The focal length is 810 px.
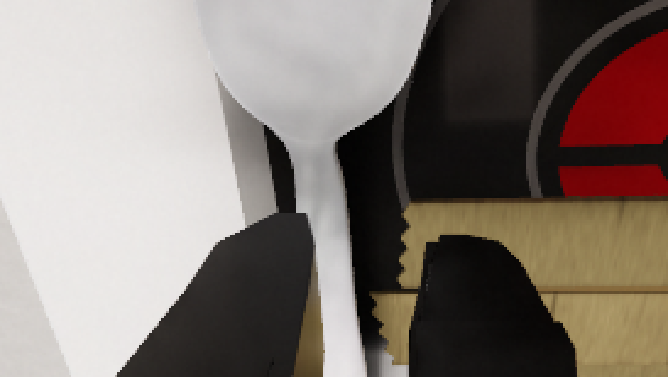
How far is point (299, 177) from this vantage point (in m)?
0.131

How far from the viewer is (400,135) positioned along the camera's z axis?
138 mm

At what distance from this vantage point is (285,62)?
0.127 meters

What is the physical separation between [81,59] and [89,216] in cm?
3.5

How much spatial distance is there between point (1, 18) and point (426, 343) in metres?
0.101

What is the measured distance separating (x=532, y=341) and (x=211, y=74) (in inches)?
3.31

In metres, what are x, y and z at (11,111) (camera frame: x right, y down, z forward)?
(-0.057, -0.014, 0.155)

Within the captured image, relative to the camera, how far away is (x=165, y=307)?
17.9 cm

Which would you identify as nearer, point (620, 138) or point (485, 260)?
point (485, 260)

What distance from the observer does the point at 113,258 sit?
0.566 ft

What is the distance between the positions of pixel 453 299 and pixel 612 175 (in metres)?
0.062

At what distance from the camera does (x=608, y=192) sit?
0.139 metres

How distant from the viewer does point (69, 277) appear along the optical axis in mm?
177

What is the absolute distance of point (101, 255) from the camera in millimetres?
172

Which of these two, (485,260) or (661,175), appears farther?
(661,175)

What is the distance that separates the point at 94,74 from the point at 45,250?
1.75 inches

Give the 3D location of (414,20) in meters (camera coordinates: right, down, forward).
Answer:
(0.011, -0.024, 0.113)

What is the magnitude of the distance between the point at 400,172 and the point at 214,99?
1.39 inches

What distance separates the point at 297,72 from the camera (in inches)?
5.01

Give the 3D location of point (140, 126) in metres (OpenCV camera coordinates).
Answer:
(-0.034, -0.012, 0.153)
